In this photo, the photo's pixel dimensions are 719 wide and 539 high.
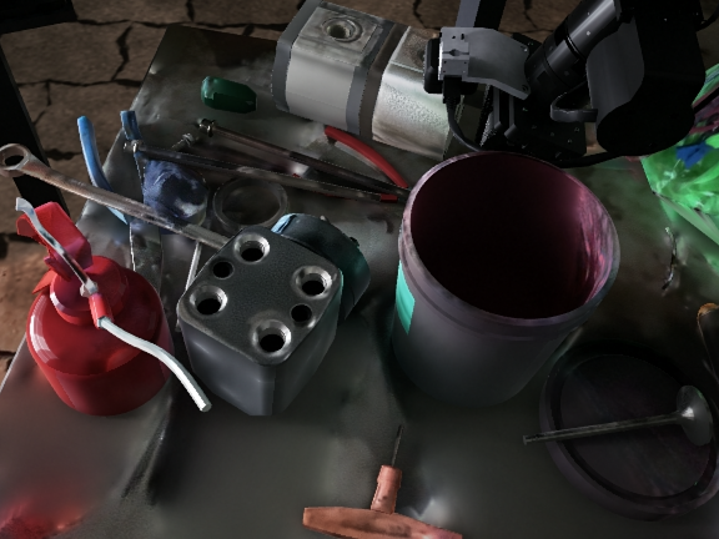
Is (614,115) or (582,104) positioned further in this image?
(582,104)

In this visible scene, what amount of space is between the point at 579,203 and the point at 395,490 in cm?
22.2

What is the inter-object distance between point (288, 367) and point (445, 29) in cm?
29.1

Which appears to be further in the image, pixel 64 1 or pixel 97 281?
pixel 64 1

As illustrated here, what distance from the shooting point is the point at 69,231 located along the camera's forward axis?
0.456 meters

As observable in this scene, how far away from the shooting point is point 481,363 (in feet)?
1.482

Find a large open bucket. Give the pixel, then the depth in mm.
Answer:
[524,241], 520 mm

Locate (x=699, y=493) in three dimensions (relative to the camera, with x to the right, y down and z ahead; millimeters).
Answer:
(229, 151, 490)

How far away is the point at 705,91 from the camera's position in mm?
645

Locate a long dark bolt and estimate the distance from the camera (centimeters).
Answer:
(211, 127), 64.1 centimeters

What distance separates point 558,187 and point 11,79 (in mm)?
614

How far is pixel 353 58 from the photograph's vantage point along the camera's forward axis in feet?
1.974

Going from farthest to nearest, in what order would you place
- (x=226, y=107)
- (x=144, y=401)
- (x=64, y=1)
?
(x=64, y=1)
(x=226, y=107)
(x=144, y=401)

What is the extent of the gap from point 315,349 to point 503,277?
0.517 feet

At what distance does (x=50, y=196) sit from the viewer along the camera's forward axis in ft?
2.997

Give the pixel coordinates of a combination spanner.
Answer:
[25,166]

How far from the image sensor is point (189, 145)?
0.634 m

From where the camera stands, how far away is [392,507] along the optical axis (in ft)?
1.533

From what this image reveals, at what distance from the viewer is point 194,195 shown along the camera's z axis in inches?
23.12

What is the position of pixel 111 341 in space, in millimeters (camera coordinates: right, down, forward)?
(-157, 45, 449)

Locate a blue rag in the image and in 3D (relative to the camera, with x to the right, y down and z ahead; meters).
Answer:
(187, 192), at (-0.141, -0.063, 0.586)
